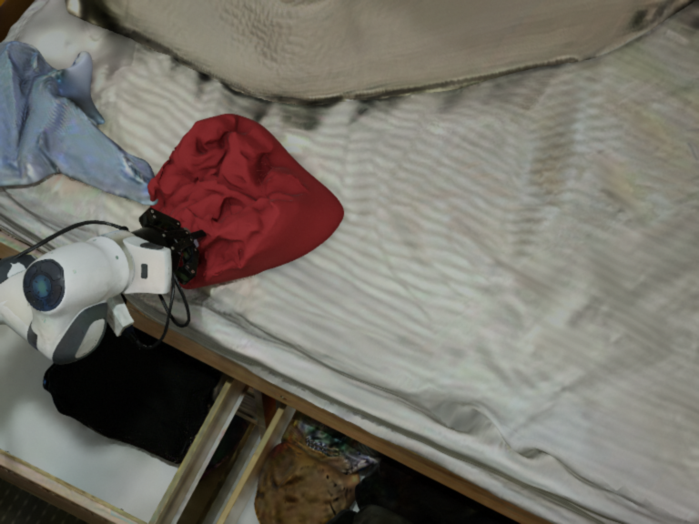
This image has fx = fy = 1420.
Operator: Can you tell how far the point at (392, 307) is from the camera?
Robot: 2.28 meters
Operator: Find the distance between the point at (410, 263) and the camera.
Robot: 2.29 meters
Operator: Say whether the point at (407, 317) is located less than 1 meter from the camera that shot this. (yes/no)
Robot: no
